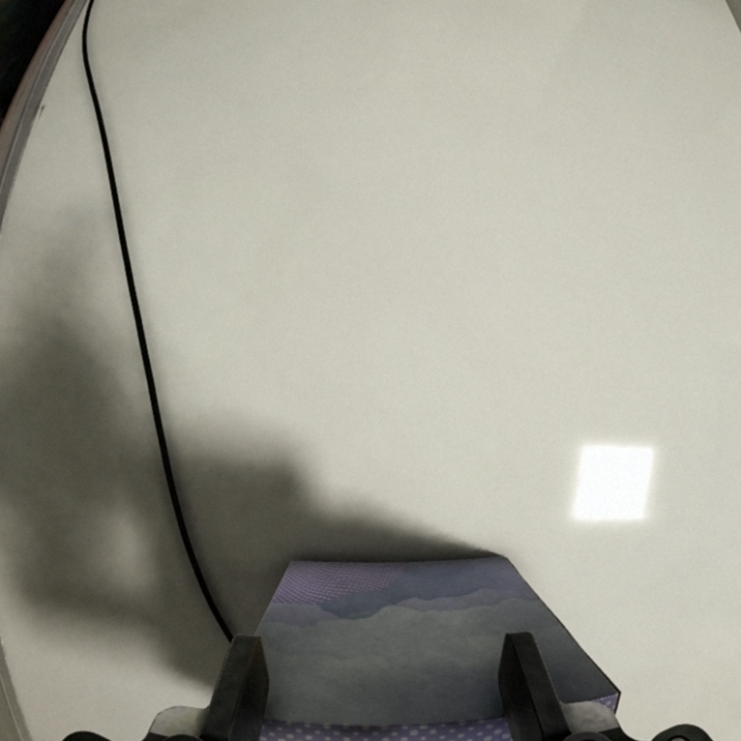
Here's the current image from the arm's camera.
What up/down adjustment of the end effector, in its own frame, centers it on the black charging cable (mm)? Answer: up: 62 mm
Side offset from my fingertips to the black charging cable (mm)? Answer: left: 126 mm
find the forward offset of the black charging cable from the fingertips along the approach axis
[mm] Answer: 124 mm
